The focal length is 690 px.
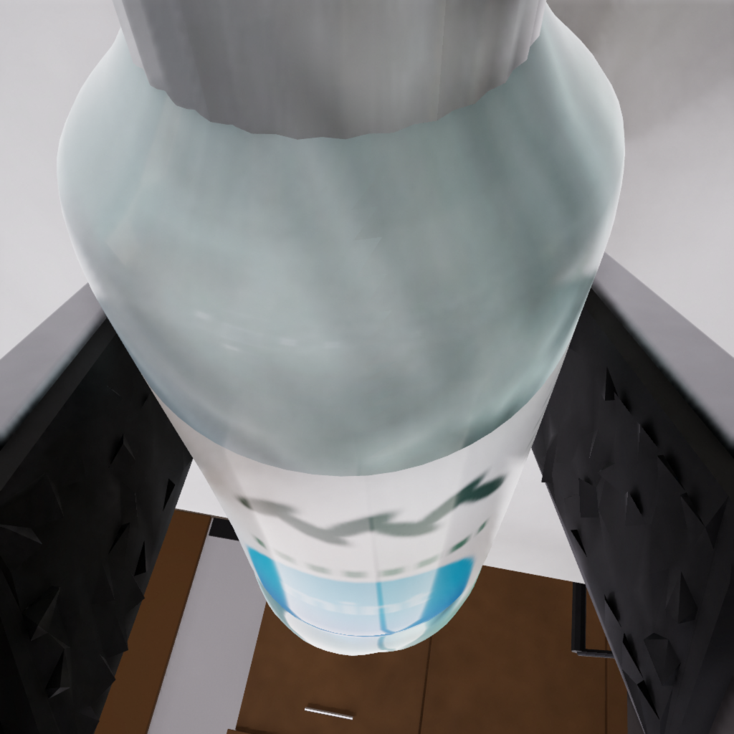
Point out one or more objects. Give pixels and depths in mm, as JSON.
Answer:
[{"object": "clear small bottle", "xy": [382, 365], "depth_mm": 39}]

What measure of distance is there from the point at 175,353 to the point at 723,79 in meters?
0.106

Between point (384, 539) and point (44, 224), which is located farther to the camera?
point (44, 224)

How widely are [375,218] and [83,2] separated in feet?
0.360

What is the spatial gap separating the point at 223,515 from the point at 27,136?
255mm

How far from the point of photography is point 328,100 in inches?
1.29

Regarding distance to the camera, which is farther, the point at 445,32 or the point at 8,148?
the point at 8,148

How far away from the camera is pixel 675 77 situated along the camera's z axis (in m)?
0.111

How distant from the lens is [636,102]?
116 mm

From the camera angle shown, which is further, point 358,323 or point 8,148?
point 8,148

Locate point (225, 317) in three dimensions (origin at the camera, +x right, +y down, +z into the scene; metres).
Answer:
(-0.008, -0.003, 0.038)

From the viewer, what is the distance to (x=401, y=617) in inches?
3.54

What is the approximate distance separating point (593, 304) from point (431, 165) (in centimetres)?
3.2

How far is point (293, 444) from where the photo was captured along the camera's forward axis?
0.047 metres

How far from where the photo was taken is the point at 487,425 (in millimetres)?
51

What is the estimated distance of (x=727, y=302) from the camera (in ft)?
0.506

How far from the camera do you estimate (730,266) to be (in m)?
0.144

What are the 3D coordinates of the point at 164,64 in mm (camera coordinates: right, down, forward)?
(-10, -15, 34)
